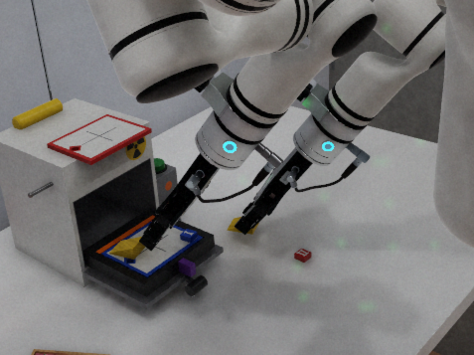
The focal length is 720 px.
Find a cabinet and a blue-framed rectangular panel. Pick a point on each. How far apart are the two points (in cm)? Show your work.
Cabinet: at (77, 203), depth ≈ 103.2 cm
Blue-framed rectangular panel: at (144, 262), depth ≈ 85.9 cm
Gap in the image plane ≈ 12.0 cm
Depth gap = 103.2 − 85.9 = 17.3 cm
Distance = √(gap in the image plane² + depth gap²) = √(12.0² + 17.3²) = 21.1 cm
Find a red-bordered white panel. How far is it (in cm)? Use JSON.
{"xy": [89, 142], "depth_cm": 85.6}
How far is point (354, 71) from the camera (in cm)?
77.5
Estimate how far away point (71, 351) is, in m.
0.803
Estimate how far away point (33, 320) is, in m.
0.856
